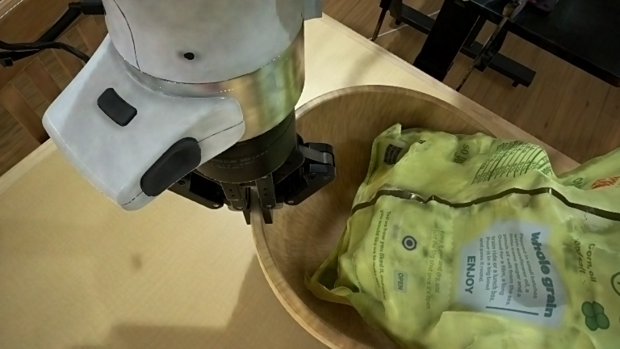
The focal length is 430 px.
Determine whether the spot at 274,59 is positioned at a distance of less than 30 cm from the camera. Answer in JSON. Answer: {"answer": true}
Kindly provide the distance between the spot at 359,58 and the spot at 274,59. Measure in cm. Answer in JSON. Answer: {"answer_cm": 48.9}
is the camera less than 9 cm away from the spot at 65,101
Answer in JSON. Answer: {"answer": false}
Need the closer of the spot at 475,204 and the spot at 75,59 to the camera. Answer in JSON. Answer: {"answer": "spot at 475,204"}
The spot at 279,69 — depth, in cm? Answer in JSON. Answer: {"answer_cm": 19.2}
